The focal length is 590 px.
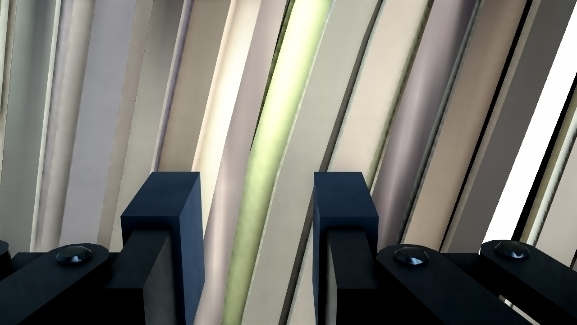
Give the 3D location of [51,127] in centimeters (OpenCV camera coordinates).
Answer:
(-5.4, -0.8, 13.3)

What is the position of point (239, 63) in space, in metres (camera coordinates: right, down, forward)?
(-0.010, -0.021, 0.123)

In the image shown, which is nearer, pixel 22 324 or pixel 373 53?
pixel 22 324

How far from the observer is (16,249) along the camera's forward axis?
0.14 meters

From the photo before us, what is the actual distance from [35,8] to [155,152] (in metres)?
0.04

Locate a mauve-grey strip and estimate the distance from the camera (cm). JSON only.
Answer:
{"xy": [449, 19], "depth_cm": 12.2}

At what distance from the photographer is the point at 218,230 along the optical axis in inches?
5.25

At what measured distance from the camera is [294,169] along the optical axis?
0.13 m

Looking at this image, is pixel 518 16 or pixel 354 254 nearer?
pixel 354 254

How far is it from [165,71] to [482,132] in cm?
7.2

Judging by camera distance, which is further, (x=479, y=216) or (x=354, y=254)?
(x=479, y=216)

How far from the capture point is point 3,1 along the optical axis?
121 mm

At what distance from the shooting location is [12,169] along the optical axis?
13.2cm

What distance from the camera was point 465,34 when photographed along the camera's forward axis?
127mm

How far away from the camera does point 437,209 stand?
13.4 centimetres

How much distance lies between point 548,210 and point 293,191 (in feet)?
0.20

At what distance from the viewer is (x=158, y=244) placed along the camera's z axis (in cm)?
6.4
